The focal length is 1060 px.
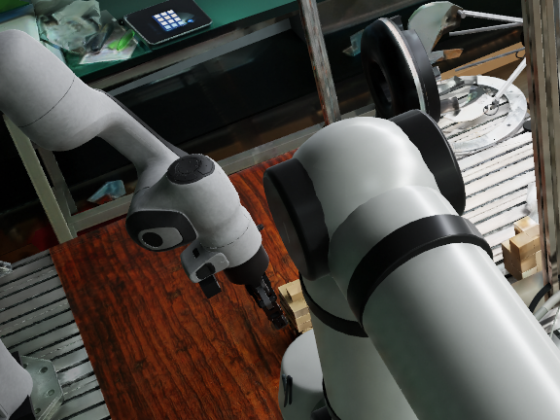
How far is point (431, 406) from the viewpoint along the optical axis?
2.114ft

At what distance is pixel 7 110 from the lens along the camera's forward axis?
4.839 ft

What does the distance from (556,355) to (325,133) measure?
0.758 ft

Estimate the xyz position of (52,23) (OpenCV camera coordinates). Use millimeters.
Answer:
(-652, -533, 3054)

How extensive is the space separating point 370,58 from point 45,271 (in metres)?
0.789

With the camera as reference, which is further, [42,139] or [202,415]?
[202,415]

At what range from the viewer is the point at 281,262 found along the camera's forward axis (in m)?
2.004

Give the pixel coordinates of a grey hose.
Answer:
(556, 296)

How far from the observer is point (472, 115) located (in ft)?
7.108

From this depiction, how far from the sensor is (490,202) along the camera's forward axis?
2.019 meters

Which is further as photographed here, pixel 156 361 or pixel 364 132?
pixel 156 361

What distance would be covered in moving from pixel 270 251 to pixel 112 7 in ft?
4.382

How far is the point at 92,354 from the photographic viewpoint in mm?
1920

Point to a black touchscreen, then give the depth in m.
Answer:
(168, 14), 2.918 m

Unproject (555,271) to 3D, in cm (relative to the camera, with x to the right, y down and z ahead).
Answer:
(42.0, 9.4, 160.5)

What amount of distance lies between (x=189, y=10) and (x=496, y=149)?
1.120 m

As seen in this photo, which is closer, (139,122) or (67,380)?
(139,122)

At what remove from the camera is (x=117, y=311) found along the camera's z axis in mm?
1999

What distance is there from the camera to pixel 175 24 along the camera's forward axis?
9.368ft
